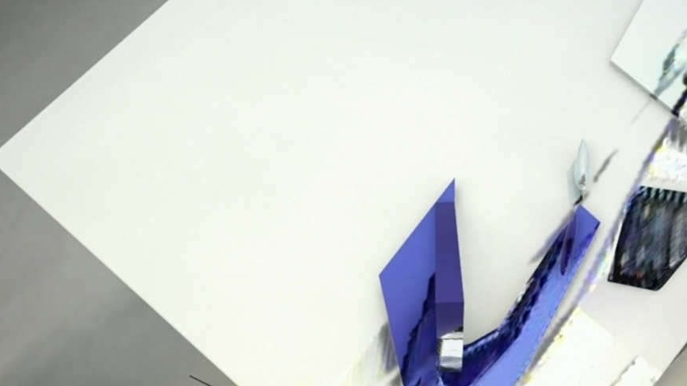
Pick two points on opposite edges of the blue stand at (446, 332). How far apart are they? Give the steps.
Actual size ≈ 14.8 cm
Opposite edges: (384, 300), (523, 371)
Apparent size = sqrt((523 - 384)^2 + (371 - 300)^2) = 156 px
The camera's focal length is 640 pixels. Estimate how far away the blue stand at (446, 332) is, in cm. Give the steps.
Distance = focal length * actual size / apparent size = 640 * 14.8 / 156 = 60.7 cm
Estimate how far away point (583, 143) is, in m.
0.648
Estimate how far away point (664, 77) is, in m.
0.710
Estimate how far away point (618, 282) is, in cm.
63.4
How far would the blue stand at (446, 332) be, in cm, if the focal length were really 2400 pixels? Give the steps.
Distance = focal length * actual size / apparent size = 2400 * 14.8 / 156 = 227.7 cm
